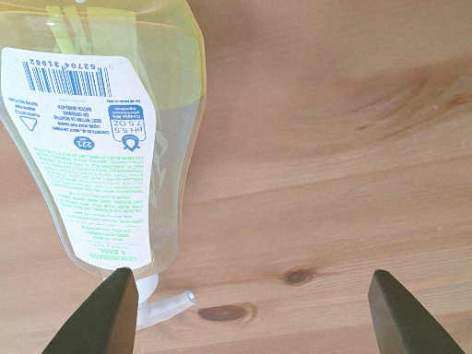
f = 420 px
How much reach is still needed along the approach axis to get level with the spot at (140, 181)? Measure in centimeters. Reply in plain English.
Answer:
4.8 cm forward.
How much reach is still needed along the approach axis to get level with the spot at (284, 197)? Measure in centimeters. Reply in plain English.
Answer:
8.7 cm forward.
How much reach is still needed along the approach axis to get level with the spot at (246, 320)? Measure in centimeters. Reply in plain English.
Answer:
9.0 cm forward.
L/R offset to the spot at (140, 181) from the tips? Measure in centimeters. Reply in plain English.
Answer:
Close to 4.0 cm left.
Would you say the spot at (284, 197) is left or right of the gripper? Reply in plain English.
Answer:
Right, no doubt.
